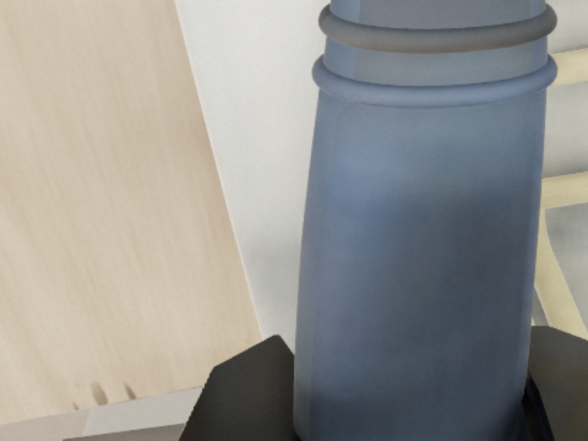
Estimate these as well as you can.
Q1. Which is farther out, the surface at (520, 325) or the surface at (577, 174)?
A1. the surface at (577, 174)

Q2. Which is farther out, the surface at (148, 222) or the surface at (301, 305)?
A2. the surface at (148, 222)

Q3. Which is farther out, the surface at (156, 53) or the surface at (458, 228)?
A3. the surface at (156, 53)

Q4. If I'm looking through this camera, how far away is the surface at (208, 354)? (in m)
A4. 0.231 meters

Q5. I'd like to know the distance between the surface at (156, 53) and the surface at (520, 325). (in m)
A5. 0.135 meters

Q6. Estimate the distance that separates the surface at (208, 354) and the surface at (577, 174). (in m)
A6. 0.111 meters

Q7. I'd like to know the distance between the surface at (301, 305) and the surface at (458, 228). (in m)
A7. 0.015 meters

